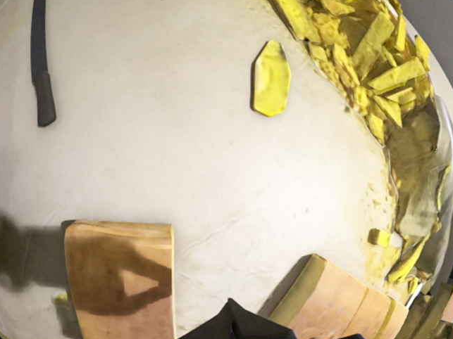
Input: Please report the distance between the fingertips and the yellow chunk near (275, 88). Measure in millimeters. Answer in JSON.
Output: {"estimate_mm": 218}
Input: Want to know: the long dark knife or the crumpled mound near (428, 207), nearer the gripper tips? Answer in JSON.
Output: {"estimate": "long dark knife"}
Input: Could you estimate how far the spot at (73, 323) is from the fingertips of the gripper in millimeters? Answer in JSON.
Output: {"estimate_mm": 221}
